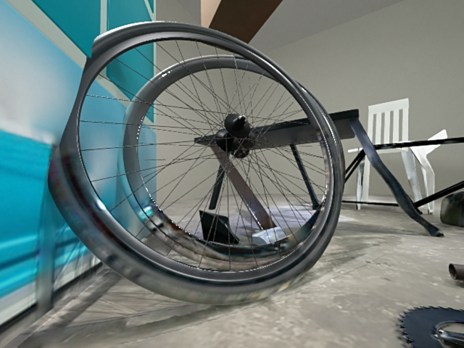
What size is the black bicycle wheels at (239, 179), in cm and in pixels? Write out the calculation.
Real size ≈ 59.0 cm
Endpoints: (67, 121), (339, 214)
Apparent size = sqrt((339 - 67)^2 + (214 - 121)^2) = 287 px
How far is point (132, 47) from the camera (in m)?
0.427
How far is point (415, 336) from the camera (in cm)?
24.7
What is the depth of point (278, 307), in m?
0.320
